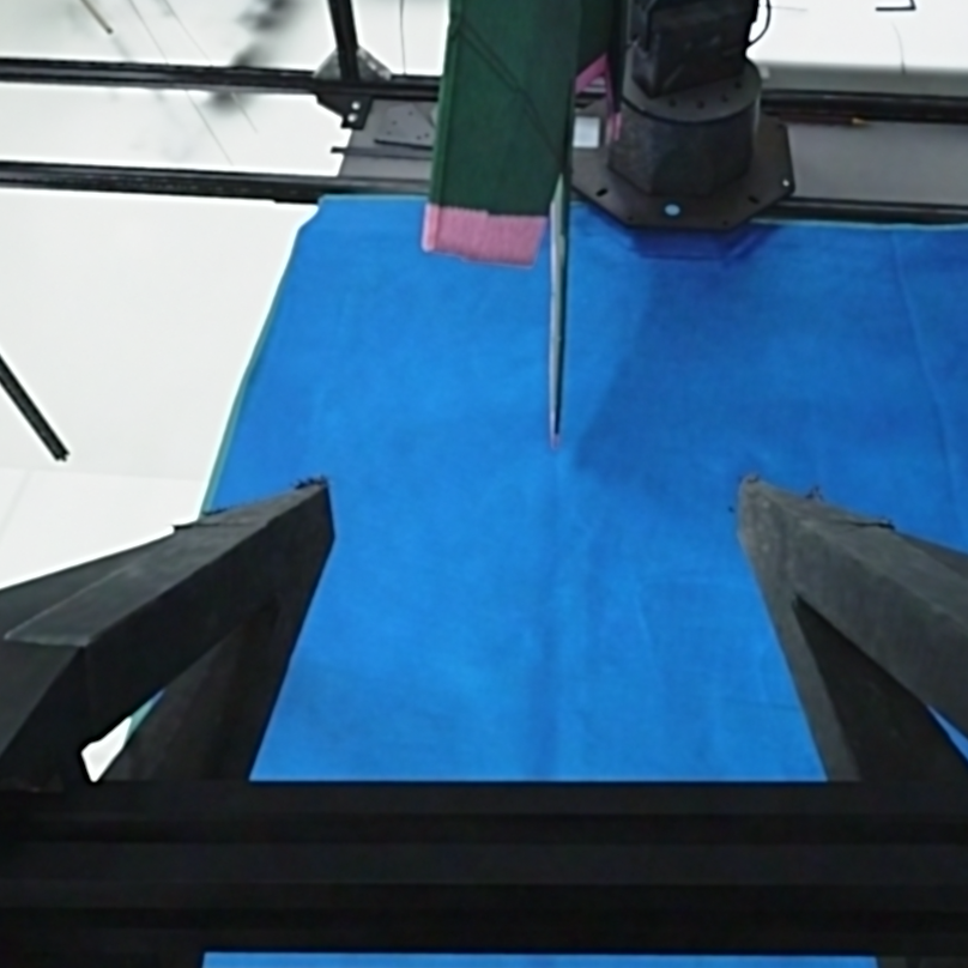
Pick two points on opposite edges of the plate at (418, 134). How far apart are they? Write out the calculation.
Physical size: about 5.1 cm
Edges: (382, 122), (432, 127)
Size in the image = sqrt((432 - 382)^2 + (127 - 122)^2) = 50 px
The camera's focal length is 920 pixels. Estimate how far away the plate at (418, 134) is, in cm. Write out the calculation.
Distance from the camera = focal length * physical size / size in the image = 920 * 5.1 / 50 = 93.8 cm
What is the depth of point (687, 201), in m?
0.79
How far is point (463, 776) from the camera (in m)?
0.55
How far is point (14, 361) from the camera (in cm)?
171.0
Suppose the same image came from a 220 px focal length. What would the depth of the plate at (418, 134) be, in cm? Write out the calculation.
Distance from the camera = focal length * physical size / size in the image = 220 * 5.1 / 50 = 22.4 cm
